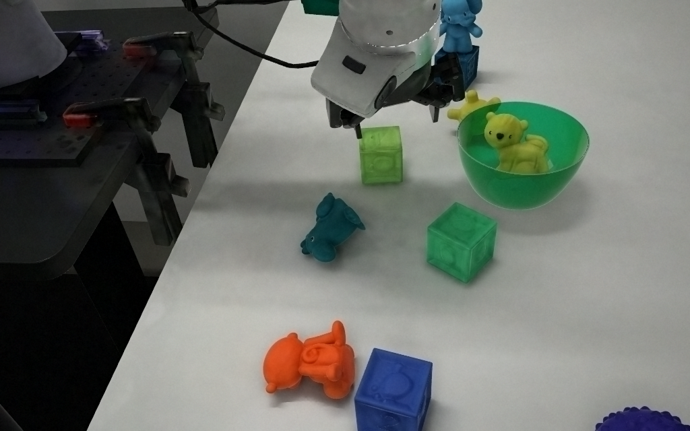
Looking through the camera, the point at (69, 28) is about 98.2 centimeters away.
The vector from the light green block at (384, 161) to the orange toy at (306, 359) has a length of 30.6 centimeters.
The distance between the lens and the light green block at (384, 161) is 75.9 centimeters.
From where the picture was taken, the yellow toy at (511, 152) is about 73.9 centimeters away.
